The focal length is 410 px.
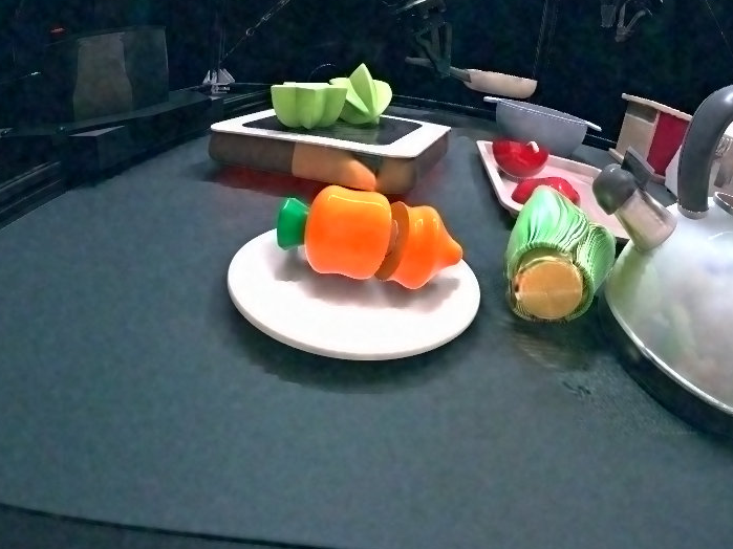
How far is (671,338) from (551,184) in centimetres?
15.8

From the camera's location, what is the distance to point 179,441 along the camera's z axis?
0.10m

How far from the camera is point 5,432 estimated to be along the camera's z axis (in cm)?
8.3

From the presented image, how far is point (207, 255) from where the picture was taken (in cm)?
18.1

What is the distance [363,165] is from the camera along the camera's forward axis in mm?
235

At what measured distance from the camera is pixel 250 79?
2.336 ft

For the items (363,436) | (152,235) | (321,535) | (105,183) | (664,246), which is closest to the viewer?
(321,535)

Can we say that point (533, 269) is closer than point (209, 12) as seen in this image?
Yes

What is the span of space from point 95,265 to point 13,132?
238 millimetres

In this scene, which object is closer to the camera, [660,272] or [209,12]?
[660,272]

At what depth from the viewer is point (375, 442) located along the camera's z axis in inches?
4.10

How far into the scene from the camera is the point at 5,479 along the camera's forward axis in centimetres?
7.0

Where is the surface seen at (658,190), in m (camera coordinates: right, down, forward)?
(0.375, -0.111, 0.425)

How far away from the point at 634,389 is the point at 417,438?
88 millimetres

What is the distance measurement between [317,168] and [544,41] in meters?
0.55

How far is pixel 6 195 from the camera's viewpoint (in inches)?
7.73

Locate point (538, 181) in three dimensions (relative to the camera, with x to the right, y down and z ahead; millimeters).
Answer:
(118, -64, 259)
